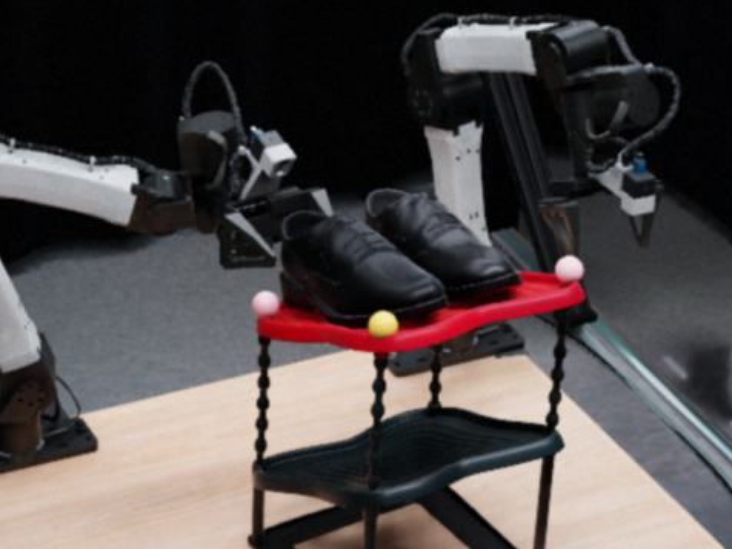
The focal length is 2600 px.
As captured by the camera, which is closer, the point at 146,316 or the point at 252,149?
the point at 252,149

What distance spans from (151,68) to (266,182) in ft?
6.25

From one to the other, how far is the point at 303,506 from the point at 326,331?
429 millimetres

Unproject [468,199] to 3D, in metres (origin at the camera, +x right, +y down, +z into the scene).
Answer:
(0.132, -0.098, 3.367)

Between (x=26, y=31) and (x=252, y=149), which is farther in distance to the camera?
(x=26, y=31)

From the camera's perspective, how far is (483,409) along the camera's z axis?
3.39m

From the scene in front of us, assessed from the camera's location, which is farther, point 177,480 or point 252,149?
point 177,480

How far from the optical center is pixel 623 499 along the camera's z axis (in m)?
3.23

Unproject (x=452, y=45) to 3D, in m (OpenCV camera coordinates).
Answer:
(0.109, -0.287, 3.260)

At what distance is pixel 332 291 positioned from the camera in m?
2.85

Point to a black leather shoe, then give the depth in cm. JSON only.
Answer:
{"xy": [323, 254], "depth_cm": 287.3}

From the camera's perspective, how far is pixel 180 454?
10.721 ft

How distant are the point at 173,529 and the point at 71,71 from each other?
185.1 centimetres

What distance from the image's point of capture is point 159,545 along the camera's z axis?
10.180ft

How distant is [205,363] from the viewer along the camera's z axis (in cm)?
472.5

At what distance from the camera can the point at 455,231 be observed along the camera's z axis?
2896mm

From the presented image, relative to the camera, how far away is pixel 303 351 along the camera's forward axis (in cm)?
477.7

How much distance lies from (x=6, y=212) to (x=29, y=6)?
0.41 meters
